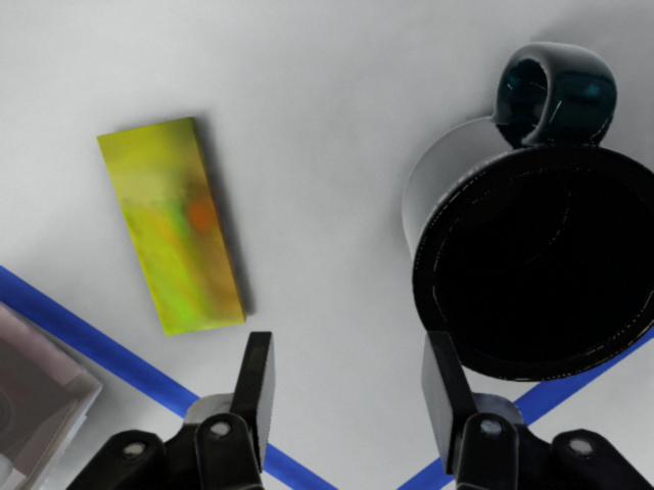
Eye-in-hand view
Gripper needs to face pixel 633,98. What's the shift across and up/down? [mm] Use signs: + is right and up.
150, 60

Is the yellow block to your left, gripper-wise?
yes

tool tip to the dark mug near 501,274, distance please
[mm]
150

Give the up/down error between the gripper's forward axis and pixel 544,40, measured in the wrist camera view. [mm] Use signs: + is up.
87

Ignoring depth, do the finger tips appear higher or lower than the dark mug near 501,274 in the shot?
lower

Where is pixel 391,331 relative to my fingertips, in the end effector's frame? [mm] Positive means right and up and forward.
34, -84, 131

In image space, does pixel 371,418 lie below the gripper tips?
yes

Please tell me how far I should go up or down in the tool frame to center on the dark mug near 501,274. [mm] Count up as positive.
-33

